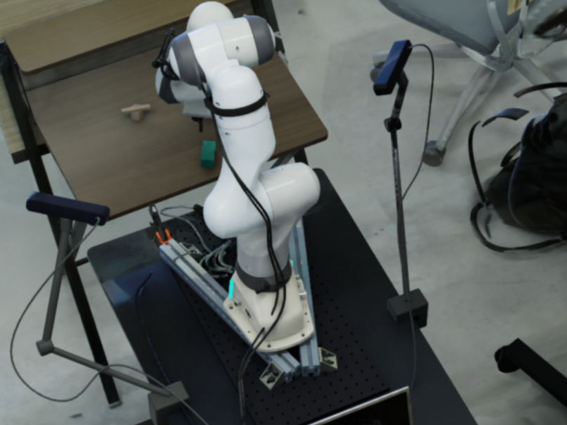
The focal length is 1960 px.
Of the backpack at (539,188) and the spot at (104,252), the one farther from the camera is the backpack at (539,188).
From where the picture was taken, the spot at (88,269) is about 18 ft away.
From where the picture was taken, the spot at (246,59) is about 13 ft away.
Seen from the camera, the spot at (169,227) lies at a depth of 15 ft.
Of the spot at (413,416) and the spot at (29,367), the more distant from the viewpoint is the spot at (29,367).
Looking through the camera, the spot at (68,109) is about 16 ft away.
